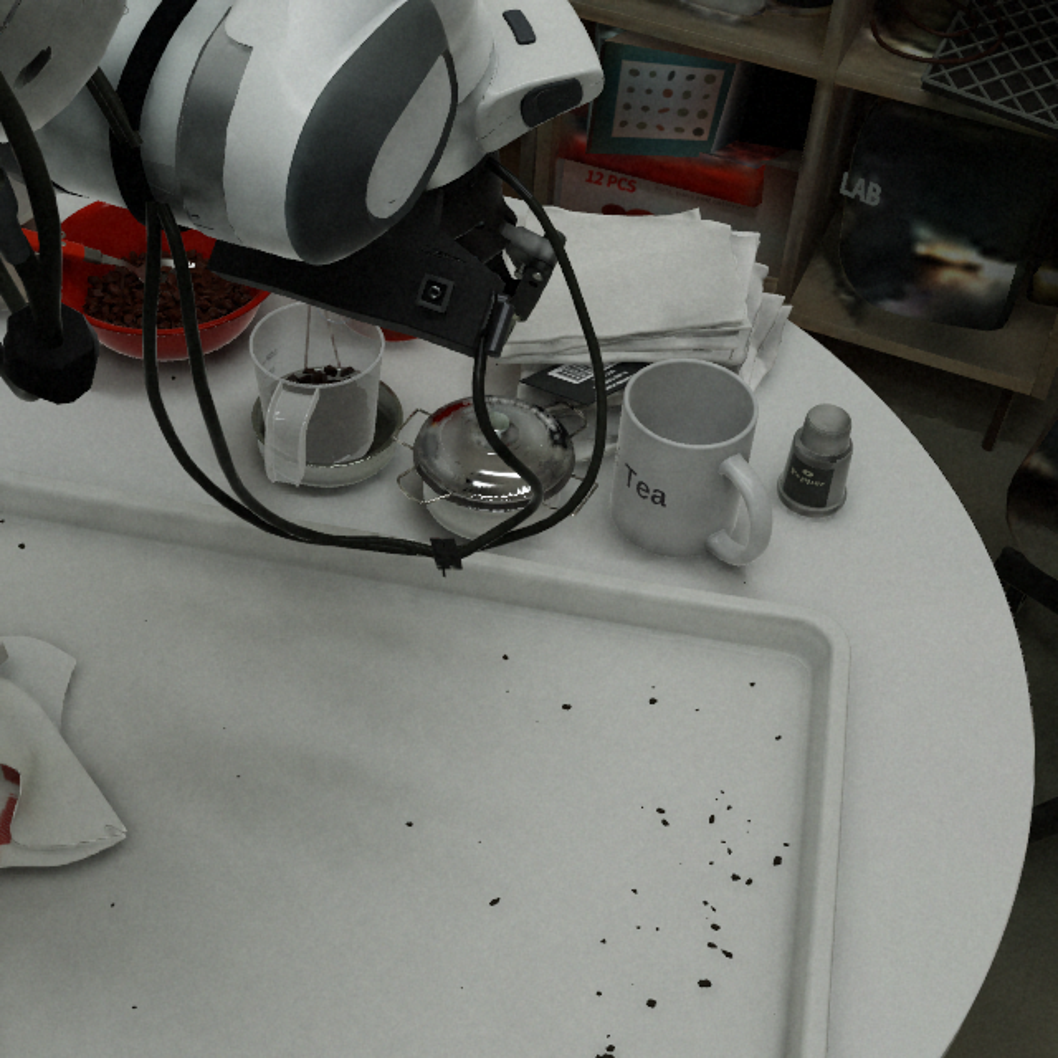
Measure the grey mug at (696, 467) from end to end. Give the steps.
Physical size ≈ 12.1 cm
Opposite edges: (685, 556), (710, 362)
Size in pixels = sqrt((710 - 685)^2 + (556 - 362)^2) = 196 px
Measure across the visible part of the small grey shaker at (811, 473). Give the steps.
Physical size ≈ 3.9 cm
Opposite edges: (785, 467), (846, 481)
Size in pixels = sqrt((846 - 785)^2 + (481 - 467)^2) = 63 px
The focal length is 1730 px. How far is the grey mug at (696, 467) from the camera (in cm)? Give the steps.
Depth = focal length * physical size / size in pixels = 1730 * 12.1 / 196 = 106.8 cm
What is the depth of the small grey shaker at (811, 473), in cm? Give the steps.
Depth = focal length * physical size / size in pixels = 1730 * 3.9 / 63 = 107.1 cm
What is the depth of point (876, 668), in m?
1.024
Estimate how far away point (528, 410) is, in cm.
108.9
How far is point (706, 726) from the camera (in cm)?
98.0
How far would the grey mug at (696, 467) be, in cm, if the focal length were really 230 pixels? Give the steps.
Depth = focal length * physical size / size in pixels = 230 * 12.1 / 196 = 14.2 cm
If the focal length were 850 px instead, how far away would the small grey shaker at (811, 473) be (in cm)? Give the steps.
Depth = focal length * physical size / size in pixels = 850 * 3.9 / 63 = 52.6 cm
